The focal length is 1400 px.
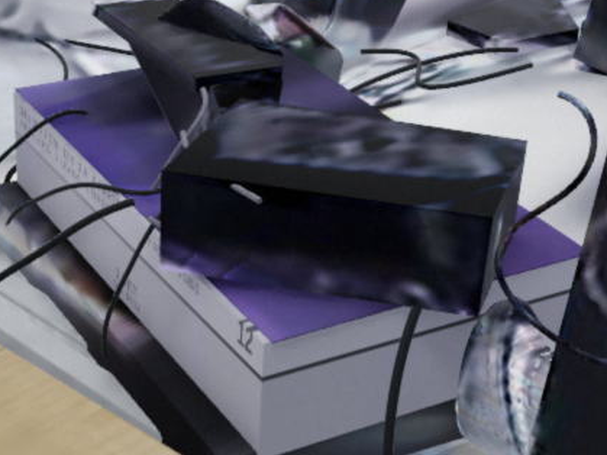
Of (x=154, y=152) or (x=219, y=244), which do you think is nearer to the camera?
(x=219, y=244)

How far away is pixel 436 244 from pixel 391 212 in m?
0.023

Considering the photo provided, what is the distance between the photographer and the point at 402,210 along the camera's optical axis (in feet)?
1.867

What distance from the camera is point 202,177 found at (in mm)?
574

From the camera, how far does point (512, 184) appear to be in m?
0.607

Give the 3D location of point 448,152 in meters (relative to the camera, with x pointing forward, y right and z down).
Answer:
(0.612, 0.063, -0.033)

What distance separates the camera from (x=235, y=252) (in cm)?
58.8

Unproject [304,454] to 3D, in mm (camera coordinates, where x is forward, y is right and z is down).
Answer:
(602, 1, 97)

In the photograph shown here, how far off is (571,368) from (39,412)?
212 mm

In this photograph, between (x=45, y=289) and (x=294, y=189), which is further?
(x=45, y=289)

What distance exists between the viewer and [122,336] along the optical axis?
655 mm

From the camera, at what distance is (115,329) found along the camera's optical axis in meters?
0.660

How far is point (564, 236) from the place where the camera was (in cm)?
65.4

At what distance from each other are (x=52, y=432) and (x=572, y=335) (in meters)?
0.207

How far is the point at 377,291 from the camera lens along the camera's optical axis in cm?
58.8

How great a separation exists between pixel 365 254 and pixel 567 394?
0.327 feet
